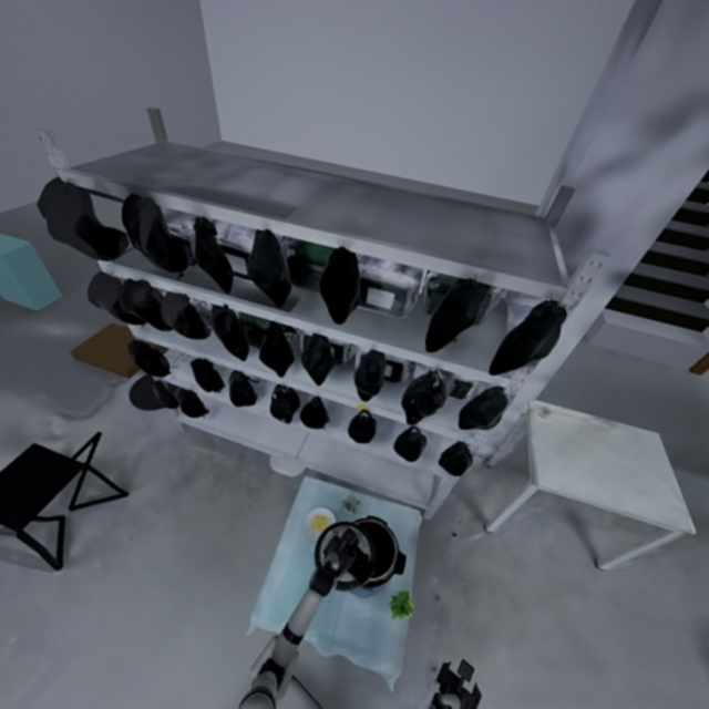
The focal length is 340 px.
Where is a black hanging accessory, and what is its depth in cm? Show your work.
Position in the image: (532, 339)
Edge pixels: (496, 375), (564, 308)
Size in pixels = √((564 - 496)² + (375 - 308)²) = 95 px
Actual size ≈ 31.6 cm
Depth = focal length × actual size / size in pixels = 340 × 31.6 / 95 = 113.1 cm
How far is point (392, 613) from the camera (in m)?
1.41
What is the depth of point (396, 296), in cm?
145.9
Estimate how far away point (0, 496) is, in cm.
174.3
